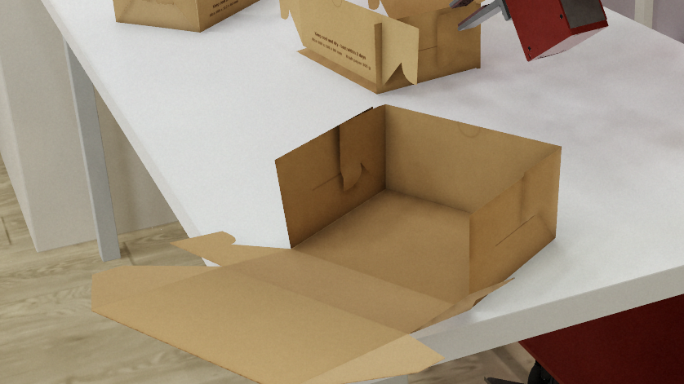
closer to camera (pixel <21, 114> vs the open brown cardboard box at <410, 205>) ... the open brown cardboard box at <410, 205>
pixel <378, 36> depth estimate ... 115.6 cm
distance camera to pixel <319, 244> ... 90.2 cm
